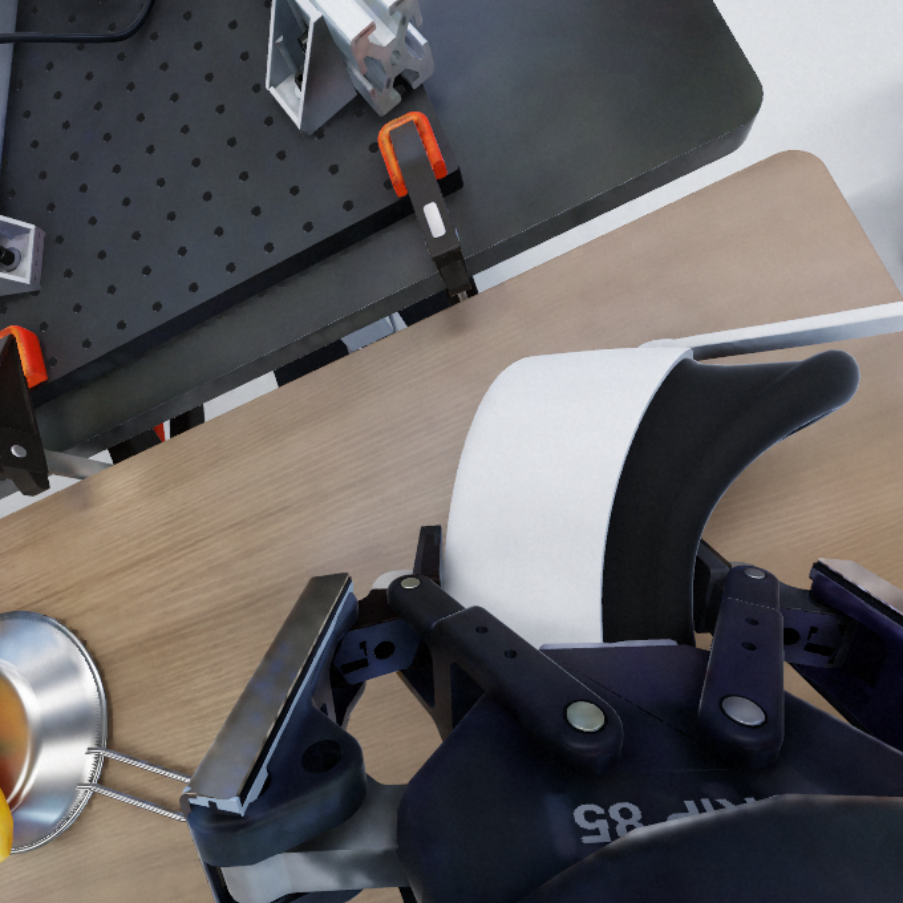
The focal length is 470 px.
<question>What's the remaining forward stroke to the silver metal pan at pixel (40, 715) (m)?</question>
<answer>0.048 m</answer>
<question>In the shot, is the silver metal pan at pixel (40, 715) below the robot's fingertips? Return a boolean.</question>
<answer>true</answer>
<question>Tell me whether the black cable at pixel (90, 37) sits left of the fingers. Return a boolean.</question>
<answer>true</answer>
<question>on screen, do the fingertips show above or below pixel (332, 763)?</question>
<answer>above</answer>
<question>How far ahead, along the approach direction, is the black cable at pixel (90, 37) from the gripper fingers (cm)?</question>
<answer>22.4 cm</answer>
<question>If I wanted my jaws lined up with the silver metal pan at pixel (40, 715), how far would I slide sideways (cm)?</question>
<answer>25.9 cm left</answer>
